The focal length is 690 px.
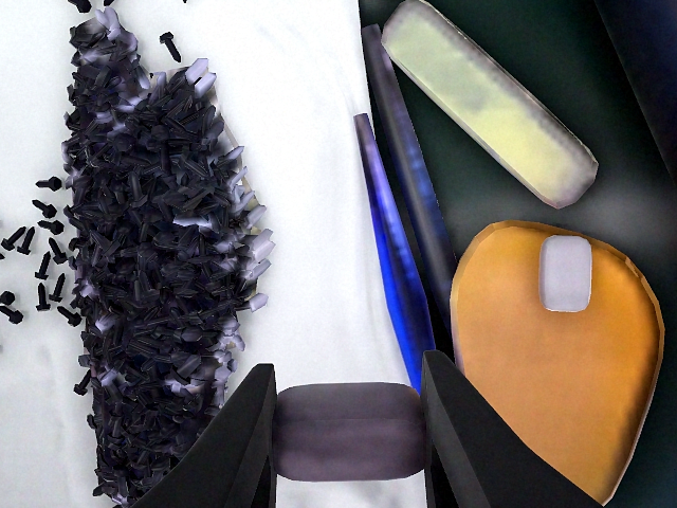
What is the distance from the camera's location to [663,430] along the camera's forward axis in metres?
0.195

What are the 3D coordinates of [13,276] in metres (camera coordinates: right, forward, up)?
(-0.107, 0.226, -0.007)

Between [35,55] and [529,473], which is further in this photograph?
[35,55]

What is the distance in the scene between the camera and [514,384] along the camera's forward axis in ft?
0.626

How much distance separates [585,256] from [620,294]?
0.017m

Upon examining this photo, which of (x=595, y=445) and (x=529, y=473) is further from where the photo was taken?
(x=595, y=445)

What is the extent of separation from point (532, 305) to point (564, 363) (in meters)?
0.018

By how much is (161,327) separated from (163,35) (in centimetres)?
8.8

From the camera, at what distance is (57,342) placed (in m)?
0.224

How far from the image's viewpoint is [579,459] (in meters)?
0.189

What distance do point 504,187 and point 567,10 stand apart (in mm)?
52

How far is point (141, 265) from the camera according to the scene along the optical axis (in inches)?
8.11

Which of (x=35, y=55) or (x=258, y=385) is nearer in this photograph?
(x=258, y=385)

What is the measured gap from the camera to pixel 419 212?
0.651 ft

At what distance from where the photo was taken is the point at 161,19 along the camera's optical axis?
21.1cm

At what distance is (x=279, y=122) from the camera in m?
0.206

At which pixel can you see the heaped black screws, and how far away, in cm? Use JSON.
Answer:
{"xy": [86, 247], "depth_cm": 21.0}

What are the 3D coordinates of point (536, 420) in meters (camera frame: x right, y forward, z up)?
(0.055, 0.190, -0.046)
